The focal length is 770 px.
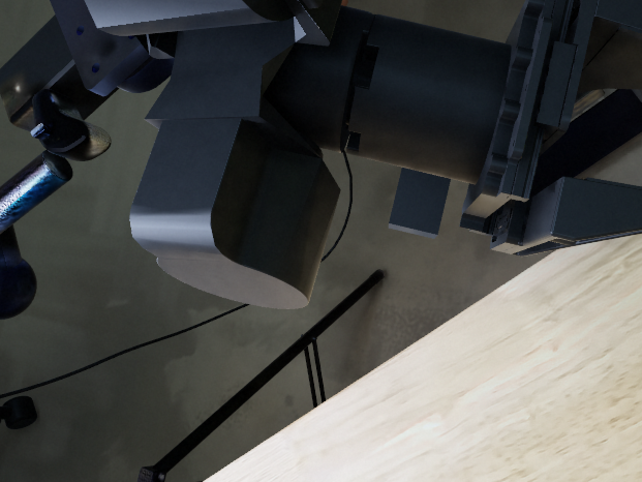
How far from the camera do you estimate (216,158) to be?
0.837ft

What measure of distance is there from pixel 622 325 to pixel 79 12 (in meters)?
0.350

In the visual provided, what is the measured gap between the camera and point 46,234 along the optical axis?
63.69 inches

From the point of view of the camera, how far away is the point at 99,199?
1.557 meters

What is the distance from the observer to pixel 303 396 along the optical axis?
123.8 cm

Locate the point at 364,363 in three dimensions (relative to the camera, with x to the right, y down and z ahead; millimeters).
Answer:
(68, 190, 1192)

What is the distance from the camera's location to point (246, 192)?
261 millimetres

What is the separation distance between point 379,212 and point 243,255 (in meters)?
0.976

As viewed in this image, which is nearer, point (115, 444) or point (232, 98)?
point (232, 98)

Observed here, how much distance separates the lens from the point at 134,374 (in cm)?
142.7

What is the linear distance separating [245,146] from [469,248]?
2.992ft

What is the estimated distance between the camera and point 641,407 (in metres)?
0.333

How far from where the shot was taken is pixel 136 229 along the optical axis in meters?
0.264

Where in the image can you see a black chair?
(20, 408)

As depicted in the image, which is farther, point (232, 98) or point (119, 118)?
point (119, 118)

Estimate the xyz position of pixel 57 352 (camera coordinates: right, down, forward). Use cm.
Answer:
(-50.9, 21.6, 153.9)

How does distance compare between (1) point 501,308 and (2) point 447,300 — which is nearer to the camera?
(1) point 501,308

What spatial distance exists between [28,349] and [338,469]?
1319 mm
